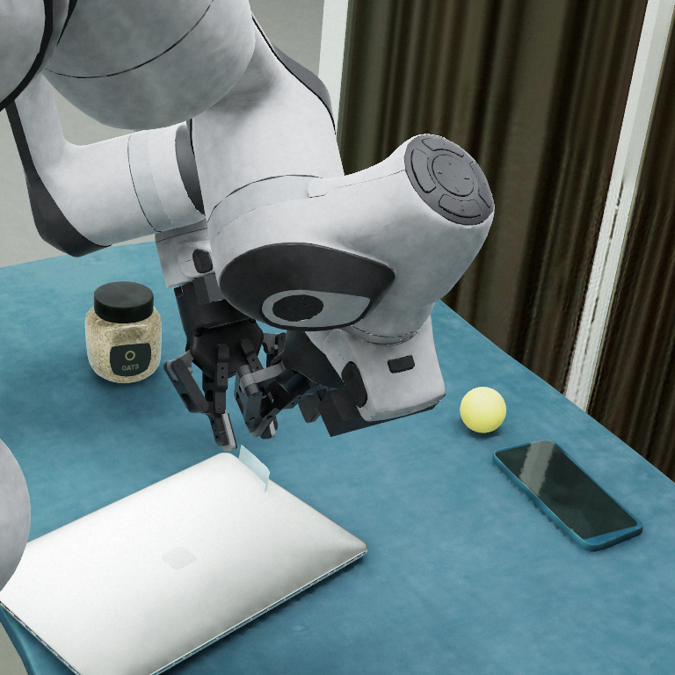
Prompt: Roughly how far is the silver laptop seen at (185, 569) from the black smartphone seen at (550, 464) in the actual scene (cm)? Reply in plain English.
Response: The straight-line distance between the silver laptop seen at (185, 569) and the black smartphone seen at (550, 464) is 42.8 centimeters.

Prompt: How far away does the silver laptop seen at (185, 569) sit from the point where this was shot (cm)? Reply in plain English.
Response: Measured from the camera, the silver laptop seen at (185, 569) is 115.6 centimeters away.

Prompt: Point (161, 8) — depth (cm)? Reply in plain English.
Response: Point (161, 8) is at a depth of 55.6 centimeters.

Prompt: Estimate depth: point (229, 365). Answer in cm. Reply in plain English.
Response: The distance from the camera to point (229, 365) is 127.9 centimeters.

